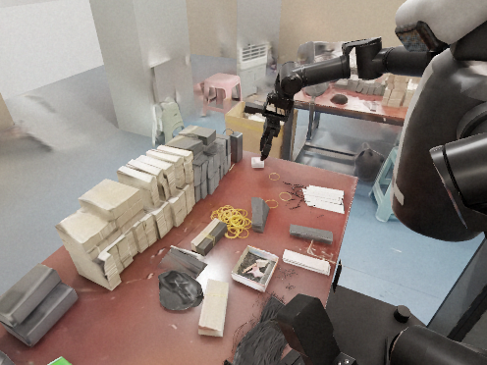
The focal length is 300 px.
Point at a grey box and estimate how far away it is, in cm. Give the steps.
Position in the image: (48, 277)
Opposite edges: (15, 283), (37, 305)
Apparent size = √((37 - 15)² + (305 - 283)²) = 31 px
Real size ≈ 7.6 cm
Distance from the camera = focal length × real size / apparent size = 300 × 7.6 / 31 = 73.5 cm
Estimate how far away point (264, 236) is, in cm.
97.6
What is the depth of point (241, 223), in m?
1.029
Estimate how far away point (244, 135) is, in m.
2.432
